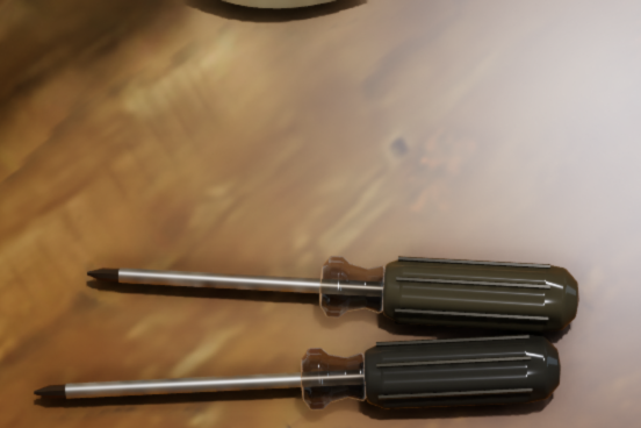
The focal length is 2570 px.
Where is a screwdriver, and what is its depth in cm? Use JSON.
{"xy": [384, 386], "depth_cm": 100.1}
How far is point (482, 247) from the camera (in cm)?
103.0
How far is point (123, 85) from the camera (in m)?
1.050
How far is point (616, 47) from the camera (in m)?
1.039
